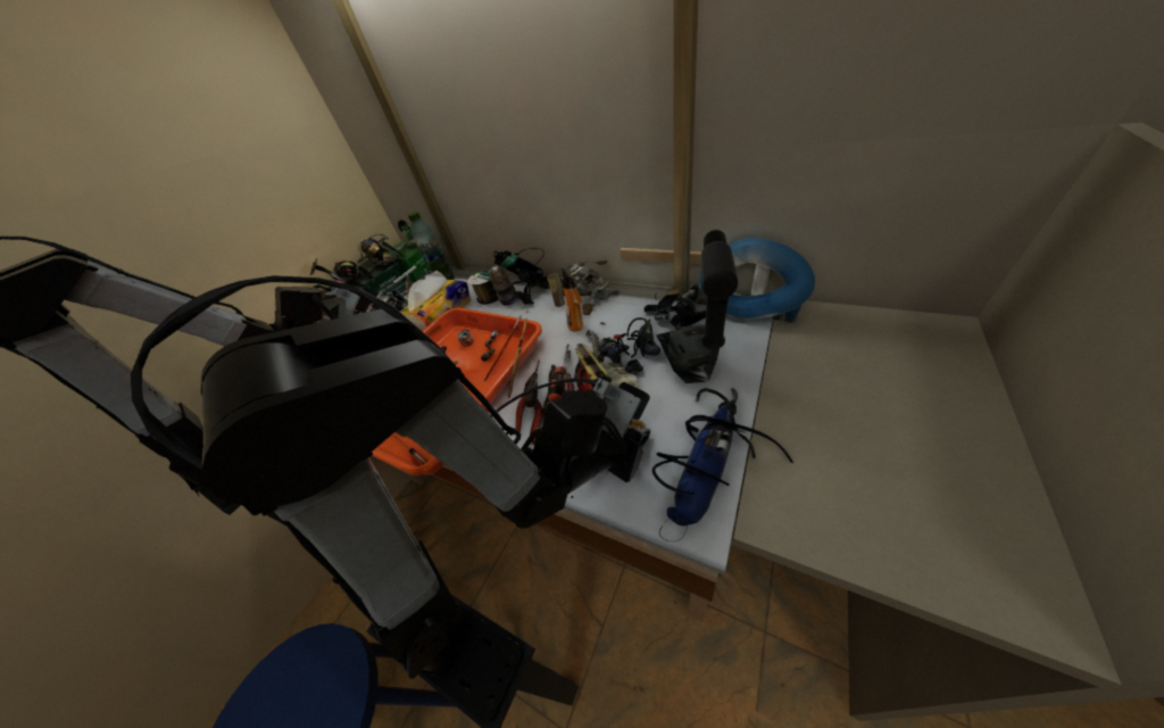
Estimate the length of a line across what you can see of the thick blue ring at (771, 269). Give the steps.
Physical size ≈ 14.9 cm
Opposite edges: (770, 317), (772, 240)
Size in the image = √((772 - 770)² + (317 - 240)²) = 77 px
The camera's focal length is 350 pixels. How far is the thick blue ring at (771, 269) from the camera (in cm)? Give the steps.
Distance from the camera = focal length · physical size / size in the image = 350 · 14.9 / 77 = 67.7 cm
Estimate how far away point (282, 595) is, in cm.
113.8
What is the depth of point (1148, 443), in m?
0.340
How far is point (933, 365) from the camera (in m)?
0.598
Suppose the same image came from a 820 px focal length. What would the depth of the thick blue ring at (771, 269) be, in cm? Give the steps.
Distance from the camera = focal length · physical size / size in the image = 820 · 14.9 / 77 = 158.7 cm
